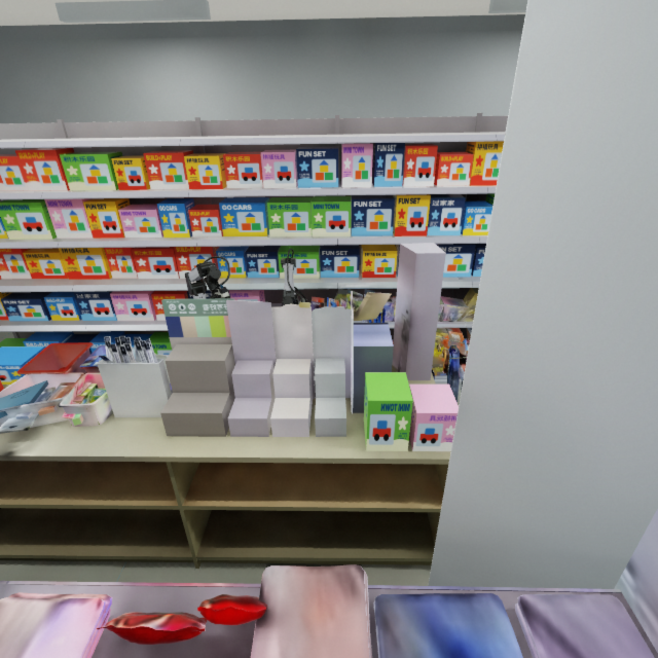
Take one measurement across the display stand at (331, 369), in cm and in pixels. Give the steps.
Real span ~ 55.5 cm
Edges: (331, 307), (331, 436)
Apparent span = 436 - 307 = 129 px
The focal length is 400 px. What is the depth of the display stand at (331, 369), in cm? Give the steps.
Distance = focal length * real span / apparent span = 400 * 55.5 / 129 = 172.1 cm
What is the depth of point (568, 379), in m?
0.881
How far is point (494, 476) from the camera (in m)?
1.093
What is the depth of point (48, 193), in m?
2.686
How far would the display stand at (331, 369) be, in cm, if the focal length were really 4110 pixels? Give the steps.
Distance = focal length * real span / apparent span = 4110 * 55.5 / 129 = 1768.3 cm
